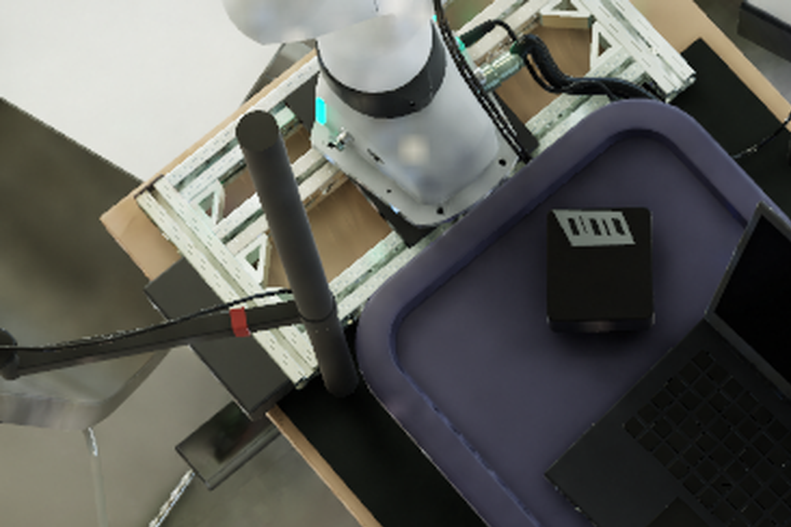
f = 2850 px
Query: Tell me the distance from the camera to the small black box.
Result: About 2.64 meters
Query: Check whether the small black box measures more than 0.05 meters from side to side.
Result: Yep
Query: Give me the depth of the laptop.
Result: About 2.61 meters
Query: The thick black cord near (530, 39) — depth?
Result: About 2.85 meters
